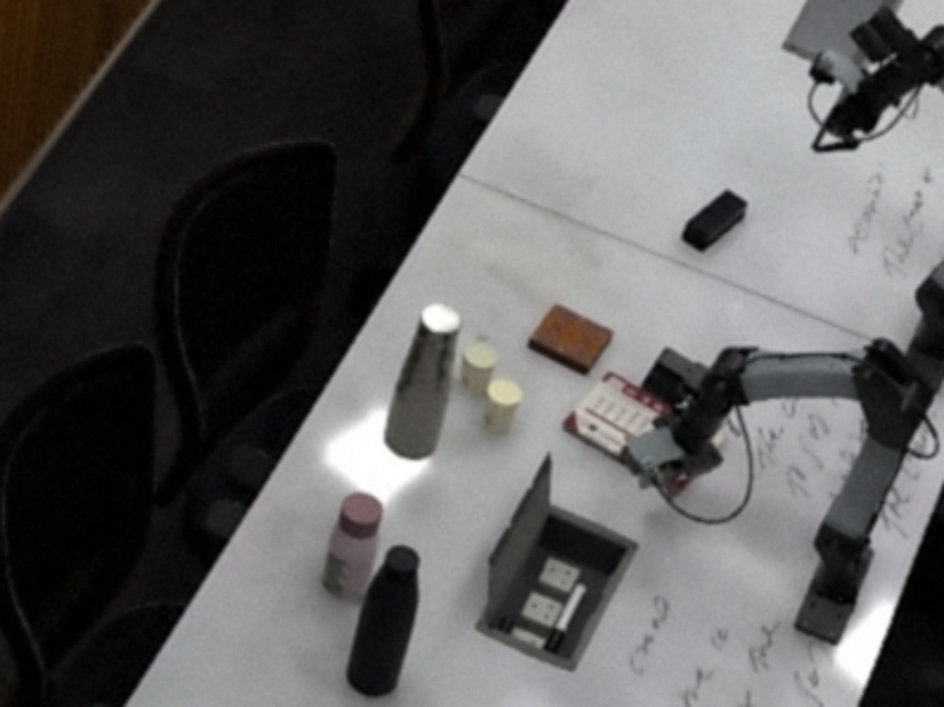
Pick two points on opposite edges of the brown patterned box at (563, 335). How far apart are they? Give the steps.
Real size ≈ 10.7 cm
Edge pixels: (540, 324), (602, 355)
Size in pixels = √((602 − 540)² + (355 − 324)²) = 69 px
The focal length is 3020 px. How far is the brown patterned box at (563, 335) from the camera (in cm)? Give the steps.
Depth = focal length × real size ÷ size in pixels = 3020 × 10.7 ÷ 69 = 468.3 cm
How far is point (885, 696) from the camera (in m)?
4.625
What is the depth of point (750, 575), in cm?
439.7
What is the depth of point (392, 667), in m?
4.082
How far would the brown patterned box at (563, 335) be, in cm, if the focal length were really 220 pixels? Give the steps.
Depth = focal length × real size ÷ size in pixels = 220 × 10.7 ÷ 69 = 34.1 cm
